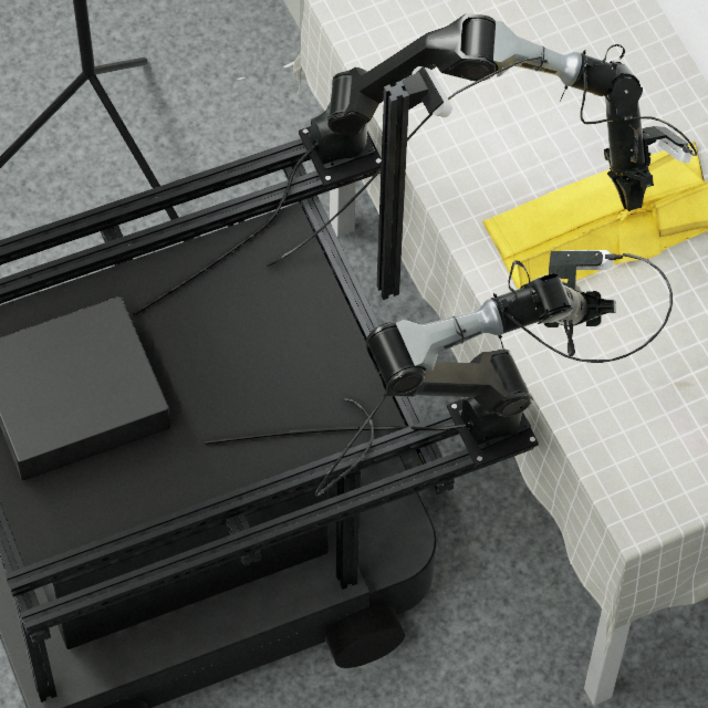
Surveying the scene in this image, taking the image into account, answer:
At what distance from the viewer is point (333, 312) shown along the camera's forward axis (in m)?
4.544

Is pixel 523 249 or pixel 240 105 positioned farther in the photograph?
pixel 240 105

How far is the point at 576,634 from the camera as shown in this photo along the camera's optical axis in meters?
5.055

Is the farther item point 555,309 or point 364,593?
point 364,593

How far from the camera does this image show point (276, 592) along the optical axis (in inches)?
189.77

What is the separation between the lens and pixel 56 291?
179.46 inches

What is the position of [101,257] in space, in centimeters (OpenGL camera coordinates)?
(-42.9, 16.4, -456.4)

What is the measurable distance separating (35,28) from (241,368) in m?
1.504

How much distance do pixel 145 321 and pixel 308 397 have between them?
310mm

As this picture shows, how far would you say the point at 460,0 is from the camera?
4.840 metres

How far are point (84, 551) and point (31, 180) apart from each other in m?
1.422

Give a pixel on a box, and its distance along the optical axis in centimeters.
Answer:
(70, 381), 439.6 centimeters

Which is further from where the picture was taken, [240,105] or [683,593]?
[240,105]

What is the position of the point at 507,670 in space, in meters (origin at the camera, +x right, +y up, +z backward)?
(0.286, -0.591, -5.018)

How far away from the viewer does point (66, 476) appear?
14.401ft

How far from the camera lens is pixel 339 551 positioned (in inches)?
186.01

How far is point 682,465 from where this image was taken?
4.391 meters

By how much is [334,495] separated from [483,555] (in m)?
0.347
